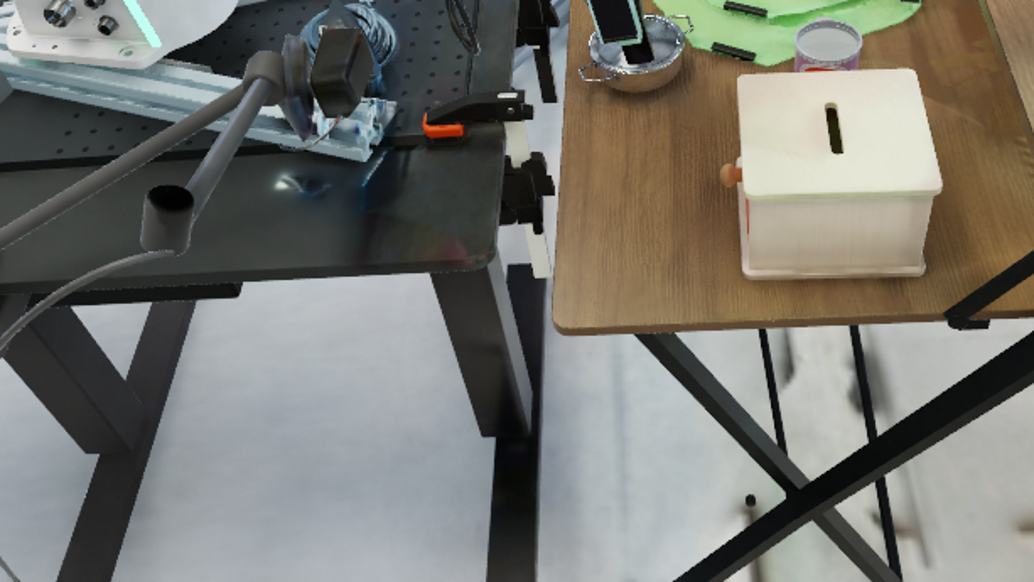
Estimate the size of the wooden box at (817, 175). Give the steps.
Actual size ≈ 18.3 cm
Edge pixels: (721, 179), (939, 171)
Apparent size = √((939 - 721)² + (179 - 171)²) = 218 px
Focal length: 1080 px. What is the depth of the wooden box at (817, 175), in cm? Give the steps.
Depth = focal length × actual size / apparent size = 1080 × 18.3 / 218 = 90.7 cm
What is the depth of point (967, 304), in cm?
87.1
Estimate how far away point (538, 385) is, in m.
1.697
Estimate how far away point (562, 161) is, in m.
1.052
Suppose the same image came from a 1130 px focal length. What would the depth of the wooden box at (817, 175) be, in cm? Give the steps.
Depth = focal length × actual size / apparent size = 1130 × 18.3 / 218 = 94.9 cm
